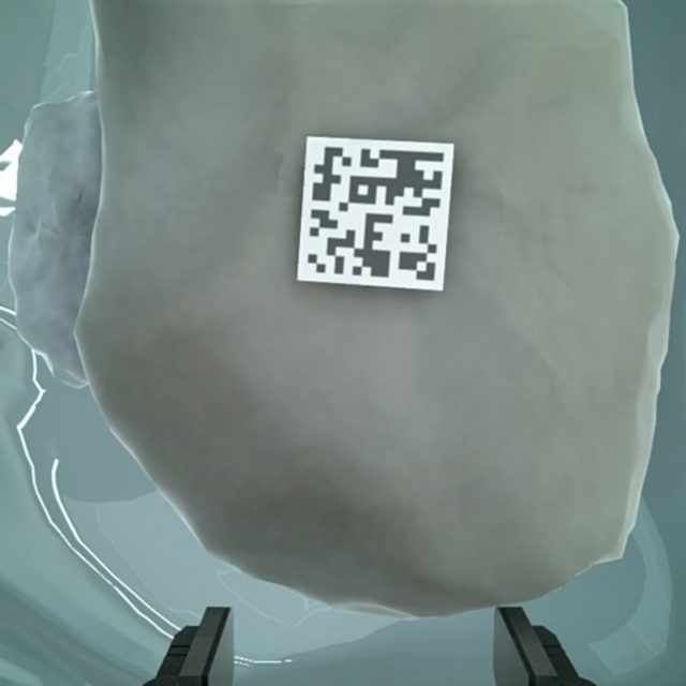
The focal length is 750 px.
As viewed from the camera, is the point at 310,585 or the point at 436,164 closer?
the point at 436,164

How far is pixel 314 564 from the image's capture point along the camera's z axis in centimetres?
18.6

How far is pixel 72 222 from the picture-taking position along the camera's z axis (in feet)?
0.759

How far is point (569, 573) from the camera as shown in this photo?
6.87 inches

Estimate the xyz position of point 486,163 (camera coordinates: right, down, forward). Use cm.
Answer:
(3.1, -3.9, 16.3)

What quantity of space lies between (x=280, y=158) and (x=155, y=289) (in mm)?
41

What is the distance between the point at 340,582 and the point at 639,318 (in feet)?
0.314

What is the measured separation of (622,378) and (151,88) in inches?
5.21

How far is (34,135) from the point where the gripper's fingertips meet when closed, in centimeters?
17.9

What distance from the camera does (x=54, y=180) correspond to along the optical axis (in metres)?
0.228

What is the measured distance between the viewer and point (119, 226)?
0.189 m

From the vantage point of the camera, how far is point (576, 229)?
0.549 feet

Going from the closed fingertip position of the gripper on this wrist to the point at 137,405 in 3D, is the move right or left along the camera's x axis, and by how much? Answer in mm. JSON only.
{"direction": "left", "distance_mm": 54}

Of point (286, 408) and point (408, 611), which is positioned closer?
point (286, 408)

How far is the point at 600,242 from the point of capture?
16.6cm

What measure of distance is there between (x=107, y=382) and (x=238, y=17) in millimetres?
90

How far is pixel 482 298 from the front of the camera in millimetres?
161

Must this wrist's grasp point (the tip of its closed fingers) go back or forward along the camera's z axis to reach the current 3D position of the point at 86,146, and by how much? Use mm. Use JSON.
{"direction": "forward", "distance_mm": 20}

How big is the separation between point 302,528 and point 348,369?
1.62 inches

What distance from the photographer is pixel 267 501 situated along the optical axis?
172mm

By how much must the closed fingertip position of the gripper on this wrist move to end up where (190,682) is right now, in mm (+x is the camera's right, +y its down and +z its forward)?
(-39, -7, -44)

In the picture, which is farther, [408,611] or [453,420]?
[408,611]

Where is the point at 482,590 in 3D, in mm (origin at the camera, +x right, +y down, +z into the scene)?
(33, 59, 179)

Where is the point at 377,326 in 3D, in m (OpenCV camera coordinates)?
(0.008, -0.004, 0.169)

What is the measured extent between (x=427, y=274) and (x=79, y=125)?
0.134 meters
